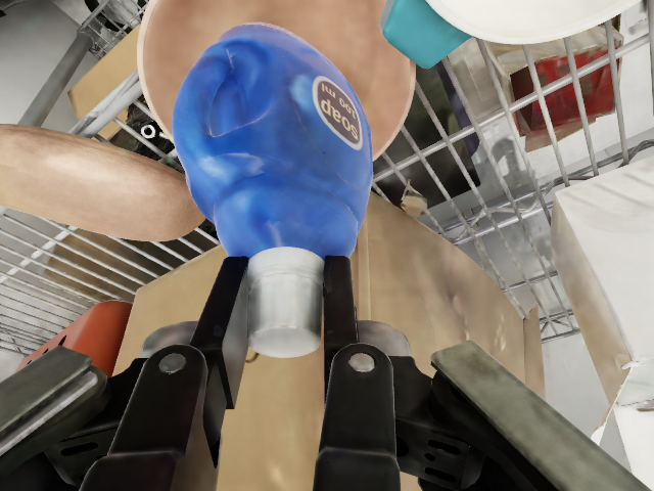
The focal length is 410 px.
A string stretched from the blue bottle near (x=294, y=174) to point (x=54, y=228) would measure 68.9cm.
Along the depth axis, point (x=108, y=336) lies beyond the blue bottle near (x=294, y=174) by 25.4cm.
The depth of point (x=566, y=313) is 47.7cm.
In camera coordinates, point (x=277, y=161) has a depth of 11.3cm.
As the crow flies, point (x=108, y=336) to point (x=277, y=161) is 33.3cm.
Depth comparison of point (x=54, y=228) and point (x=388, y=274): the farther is point (x=54, y=228).
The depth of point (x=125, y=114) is 63.5cm.
